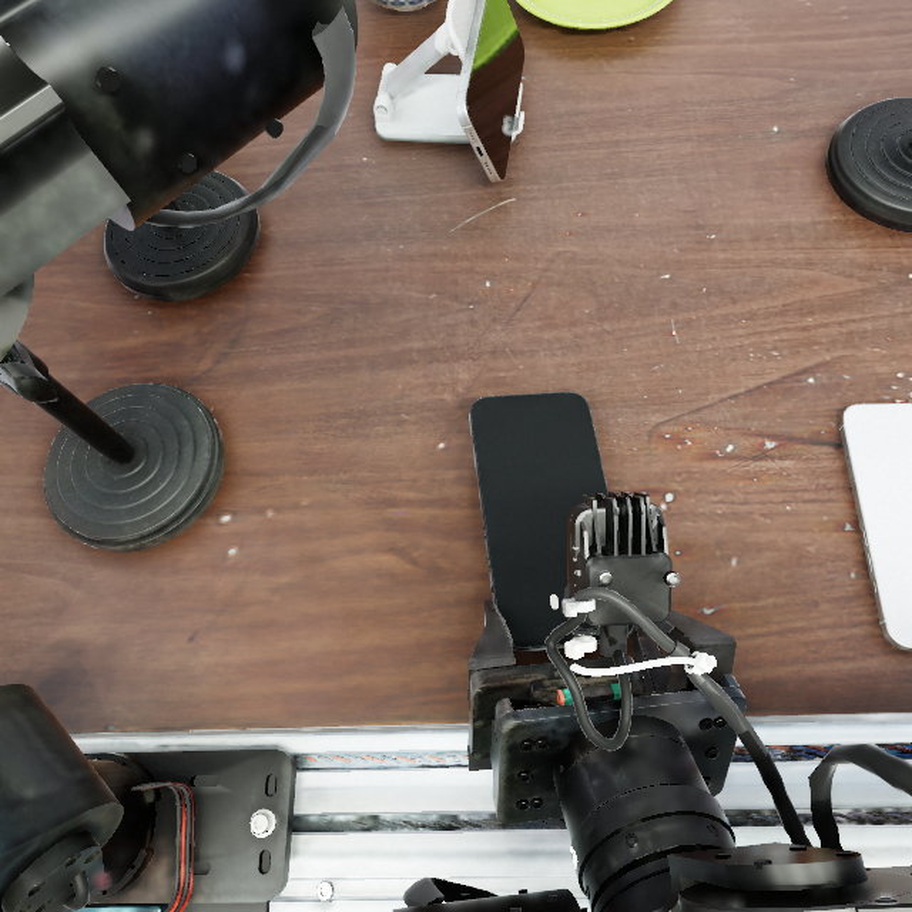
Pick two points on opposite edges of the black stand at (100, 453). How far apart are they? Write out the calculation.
True size ≈ 10.3 cm
Edges: (75, 539), (121, 386)
Size in the image = √((121 - 75)² + (539 - 386)²) = 160 px
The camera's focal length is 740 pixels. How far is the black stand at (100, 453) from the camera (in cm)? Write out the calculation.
Distance = focal length · true size / size in the image = 740 · 10.3 / 160 = 47.6 cm
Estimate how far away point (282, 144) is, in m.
0.58
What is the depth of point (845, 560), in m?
0.42
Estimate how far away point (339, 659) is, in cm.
42.3
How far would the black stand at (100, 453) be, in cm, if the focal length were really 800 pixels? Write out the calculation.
Distance = focal length · true size / size in the image = 800 · 10.3 / 160 = 51.5 cm
